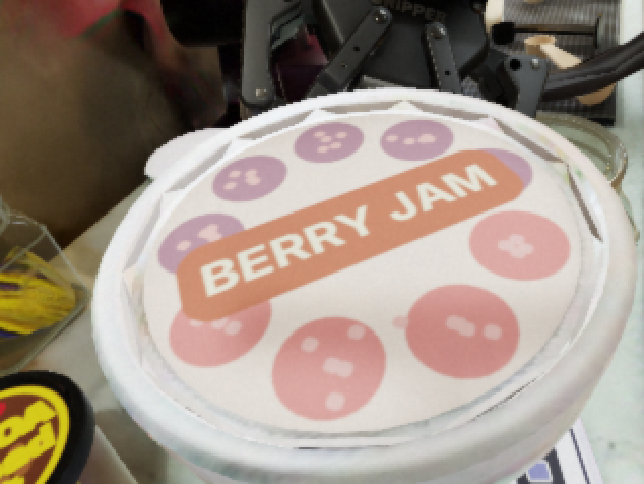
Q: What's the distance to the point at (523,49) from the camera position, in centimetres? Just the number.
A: 69.6
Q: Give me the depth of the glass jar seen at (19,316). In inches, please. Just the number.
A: 16.4
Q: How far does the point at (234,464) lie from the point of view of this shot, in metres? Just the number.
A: 0.085
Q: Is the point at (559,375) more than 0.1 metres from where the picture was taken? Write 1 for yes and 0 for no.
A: 0
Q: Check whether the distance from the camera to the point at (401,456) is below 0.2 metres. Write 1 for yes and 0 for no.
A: 1
